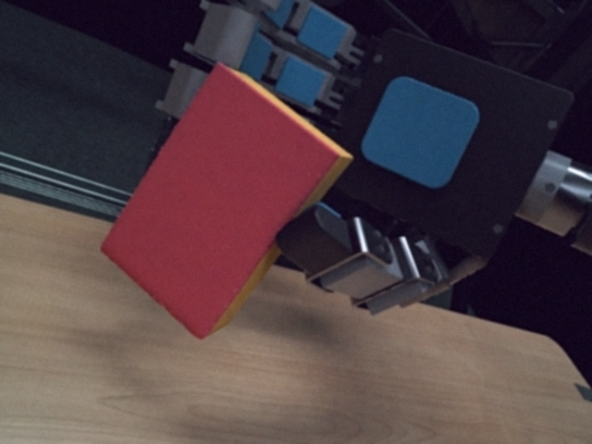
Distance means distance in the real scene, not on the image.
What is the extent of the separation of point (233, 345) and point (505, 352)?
1.119 feet

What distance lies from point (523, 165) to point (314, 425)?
199 millimetres

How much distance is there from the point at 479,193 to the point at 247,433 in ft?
0.618

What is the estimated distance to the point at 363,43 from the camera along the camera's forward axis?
13.47 inches

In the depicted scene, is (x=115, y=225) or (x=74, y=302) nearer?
(x=115, y=225)

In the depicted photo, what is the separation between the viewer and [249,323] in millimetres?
364

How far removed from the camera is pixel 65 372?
0.262m

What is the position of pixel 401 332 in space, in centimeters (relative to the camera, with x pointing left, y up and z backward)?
(-9.4, -9.8, -46.7)

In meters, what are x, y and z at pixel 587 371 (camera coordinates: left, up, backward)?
(-0.923, -0.473, -1.667)

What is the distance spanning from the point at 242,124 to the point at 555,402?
477 millimetres

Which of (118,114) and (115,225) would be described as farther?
(118,114)

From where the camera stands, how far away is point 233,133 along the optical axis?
0.755 ft

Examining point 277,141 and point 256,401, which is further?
point 256,401

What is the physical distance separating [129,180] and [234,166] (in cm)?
132.4

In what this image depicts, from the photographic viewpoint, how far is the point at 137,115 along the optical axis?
5.763 ft

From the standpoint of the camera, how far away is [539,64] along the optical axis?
30.40 inches

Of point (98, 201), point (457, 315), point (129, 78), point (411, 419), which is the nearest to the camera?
point (411, 419)

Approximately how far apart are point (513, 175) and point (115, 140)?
1.468 m

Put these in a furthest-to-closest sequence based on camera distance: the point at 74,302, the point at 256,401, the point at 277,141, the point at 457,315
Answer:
1. the point at 457,315
2. the point at 256,401
3. the point at 74,302
4. the point at 277,141

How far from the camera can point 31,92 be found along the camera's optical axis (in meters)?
1.522

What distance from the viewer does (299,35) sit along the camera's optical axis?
1.032ft

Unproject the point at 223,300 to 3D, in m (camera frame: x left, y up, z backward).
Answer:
(0.033, -0.036, -0.239)

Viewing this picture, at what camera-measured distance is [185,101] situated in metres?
0.244
